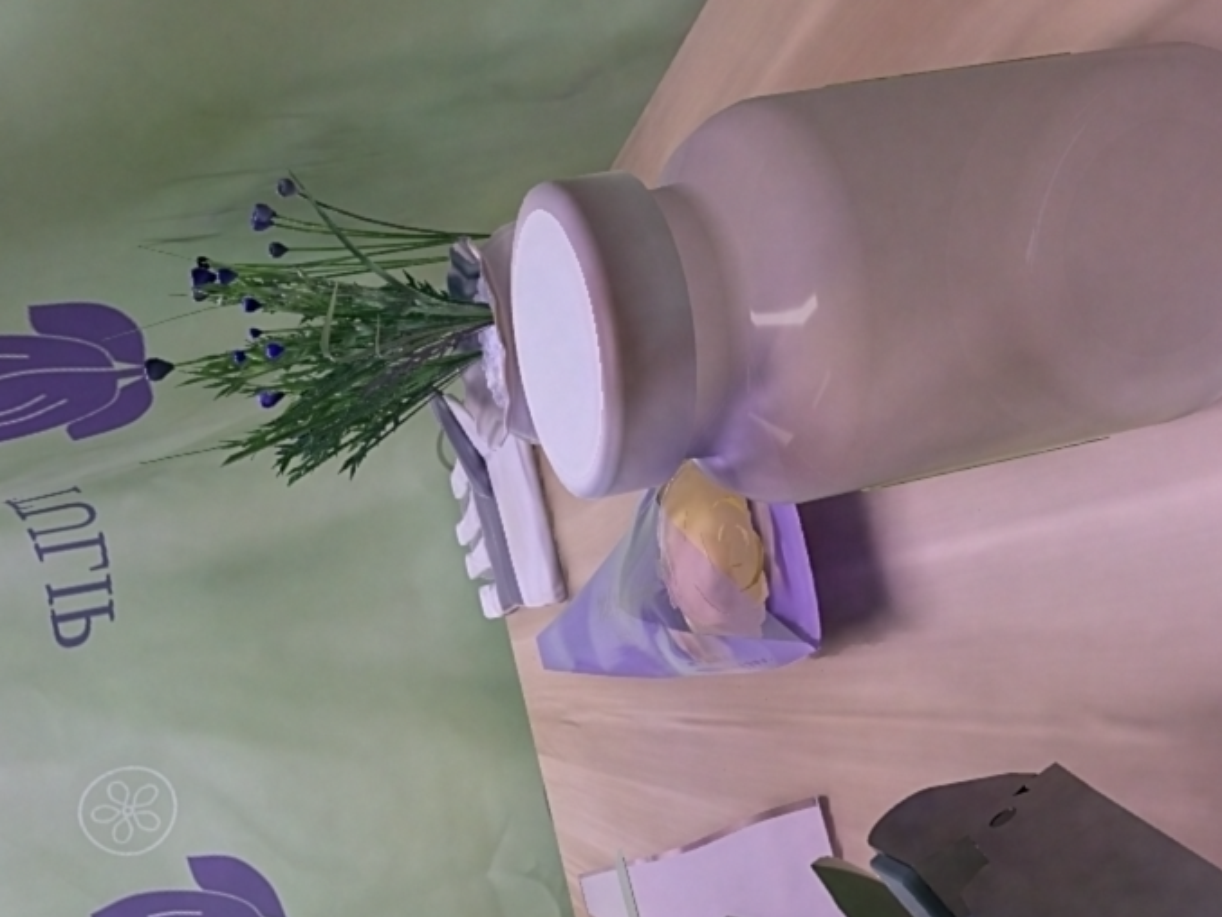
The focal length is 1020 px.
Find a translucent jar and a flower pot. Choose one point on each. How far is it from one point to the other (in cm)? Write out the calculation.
Translucent jar: at (984, 338), depth ≈ 14.5 cm
Flower pot: at (403, 309), depth ≈ 40.0 cm
Difference in the image plane ≈ 12.9 cm
Depth difference = 40.0 - 14.5 = 25.5 cm
Total distance = √(difference in the image plane² + depth difference²) = √(12.9² + 25.5²) = 28.6 cm
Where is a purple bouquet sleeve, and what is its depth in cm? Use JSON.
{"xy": [611, 625], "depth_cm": 49.2}
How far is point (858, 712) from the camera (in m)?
0.32
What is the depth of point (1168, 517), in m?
0.20
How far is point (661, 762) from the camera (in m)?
0.52
